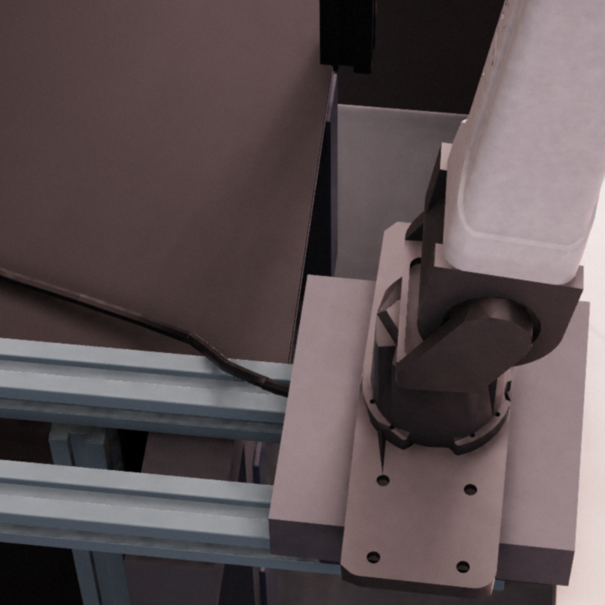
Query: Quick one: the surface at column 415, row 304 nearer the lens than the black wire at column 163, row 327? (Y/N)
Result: Y
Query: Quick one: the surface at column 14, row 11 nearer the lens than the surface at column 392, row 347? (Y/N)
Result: N
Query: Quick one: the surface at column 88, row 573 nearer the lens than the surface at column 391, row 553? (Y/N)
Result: N
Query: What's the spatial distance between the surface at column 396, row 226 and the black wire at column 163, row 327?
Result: 139 mm
